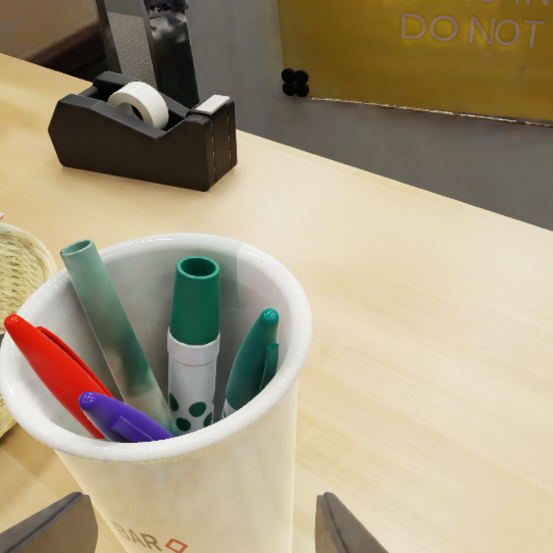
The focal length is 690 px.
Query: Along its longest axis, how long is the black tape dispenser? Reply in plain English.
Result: Somewhere around 140mm.
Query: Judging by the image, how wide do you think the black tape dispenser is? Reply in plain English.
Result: About 69mm across.
